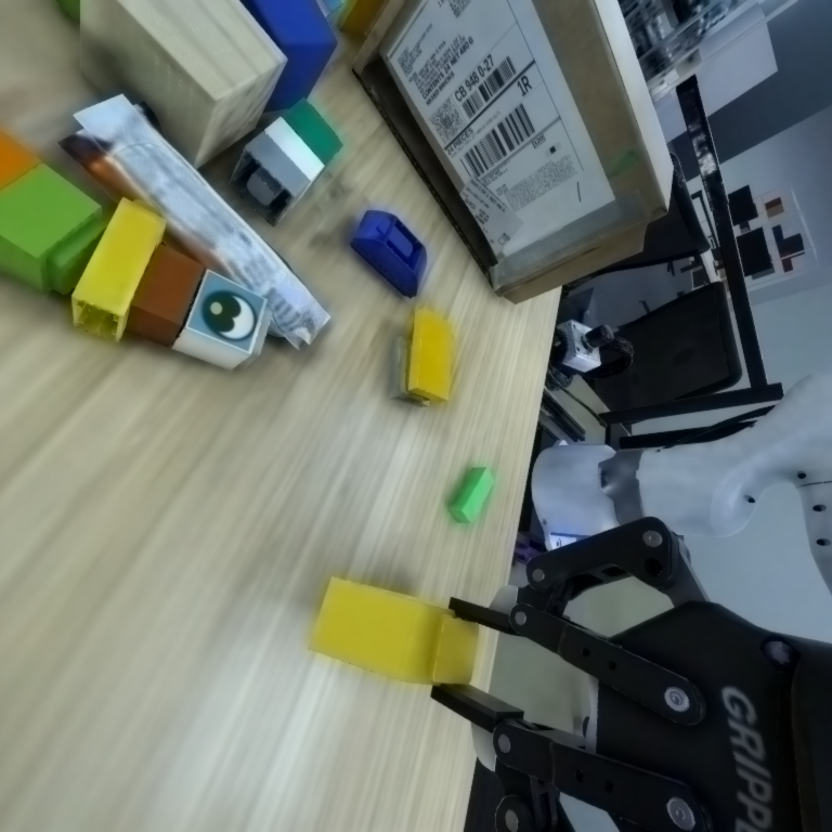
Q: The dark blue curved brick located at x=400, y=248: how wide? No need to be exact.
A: 4 centimeters
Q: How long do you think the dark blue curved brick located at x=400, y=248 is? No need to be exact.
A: 6 centimeters
